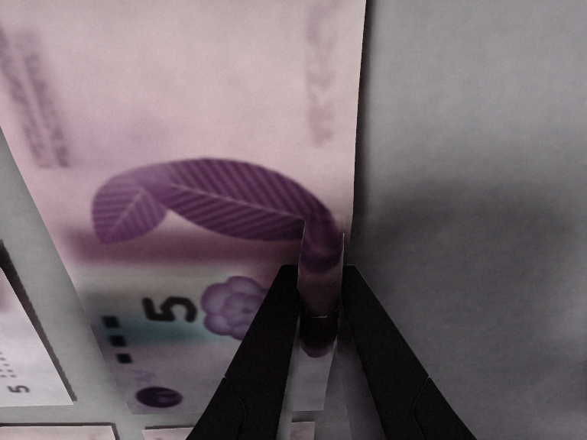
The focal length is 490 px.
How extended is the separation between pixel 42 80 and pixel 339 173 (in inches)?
2.13

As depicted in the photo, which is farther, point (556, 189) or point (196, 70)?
point (556, 189)

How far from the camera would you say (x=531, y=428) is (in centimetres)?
19.8

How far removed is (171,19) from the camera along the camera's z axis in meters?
0.076

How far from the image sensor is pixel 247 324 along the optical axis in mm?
127

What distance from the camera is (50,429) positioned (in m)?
0.172

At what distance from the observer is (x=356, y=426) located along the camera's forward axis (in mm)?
96

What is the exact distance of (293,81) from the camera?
8.3 cm

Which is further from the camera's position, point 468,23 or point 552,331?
point 552,331

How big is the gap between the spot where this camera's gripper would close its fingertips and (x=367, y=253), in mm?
17

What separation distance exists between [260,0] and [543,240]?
9.2 centimetres

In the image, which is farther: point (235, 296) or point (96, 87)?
point (235, 296)

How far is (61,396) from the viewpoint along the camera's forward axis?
0.158 meters

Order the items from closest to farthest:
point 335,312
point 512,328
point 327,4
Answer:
point 327,4 < point 335,312 < point 512,328

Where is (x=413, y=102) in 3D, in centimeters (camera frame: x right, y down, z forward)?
(2.3, -2.3, 9.6)

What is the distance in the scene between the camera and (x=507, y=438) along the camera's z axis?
203mm

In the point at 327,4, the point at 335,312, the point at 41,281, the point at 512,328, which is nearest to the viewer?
the point at 327,4

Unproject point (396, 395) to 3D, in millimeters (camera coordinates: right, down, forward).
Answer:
(17, 29, 80)

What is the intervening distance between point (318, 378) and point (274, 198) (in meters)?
0.072

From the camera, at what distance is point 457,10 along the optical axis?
84 mm

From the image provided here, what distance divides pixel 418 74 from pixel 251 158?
35 millimetres

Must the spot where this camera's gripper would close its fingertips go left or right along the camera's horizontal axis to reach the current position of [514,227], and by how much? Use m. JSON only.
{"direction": "right", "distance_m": 0.049}

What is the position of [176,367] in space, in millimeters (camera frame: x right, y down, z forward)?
(-33, 42, 140)

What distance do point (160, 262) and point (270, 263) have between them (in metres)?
0.025

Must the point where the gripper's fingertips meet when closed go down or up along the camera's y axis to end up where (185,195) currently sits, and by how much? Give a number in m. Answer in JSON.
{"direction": "up", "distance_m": 0.019}

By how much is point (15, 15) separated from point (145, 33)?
0.064 ft

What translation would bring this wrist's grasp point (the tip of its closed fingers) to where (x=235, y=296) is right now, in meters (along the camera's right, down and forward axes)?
(-0.019, 0.005, 0.004)
